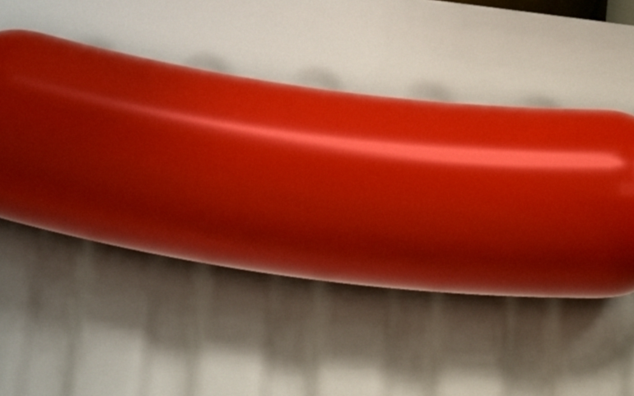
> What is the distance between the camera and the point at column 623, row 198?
28.9cm
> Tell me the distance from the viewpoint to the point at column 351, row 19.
33.2cm
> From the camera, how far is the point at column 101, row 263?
31.1cm
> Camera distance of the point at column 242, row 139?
28.9cm
